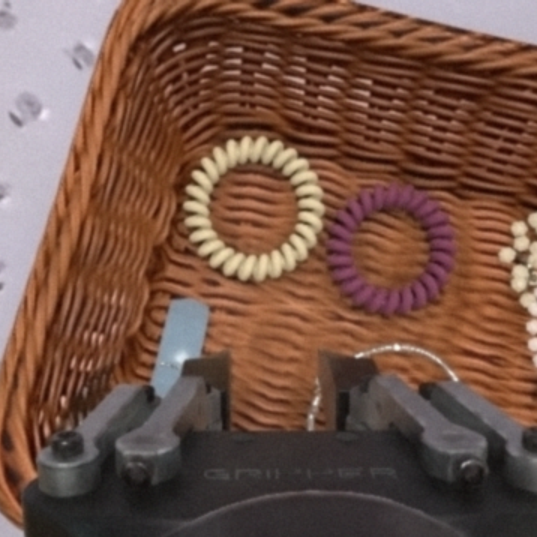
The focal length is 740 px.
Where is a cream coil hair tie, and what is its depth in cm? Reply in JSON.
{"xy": [302, 254], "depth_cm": 27.9}
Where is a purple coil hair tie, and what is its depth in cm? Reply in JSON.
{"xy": [362, 291], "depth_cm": 27.4}
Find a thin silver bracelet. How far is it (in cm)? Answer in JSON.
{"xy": [399, 347], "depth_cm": 27.9}
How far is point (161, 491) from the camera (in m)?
0.121
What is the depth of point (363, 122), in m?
0.277
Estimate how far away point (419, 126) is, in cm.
27.1
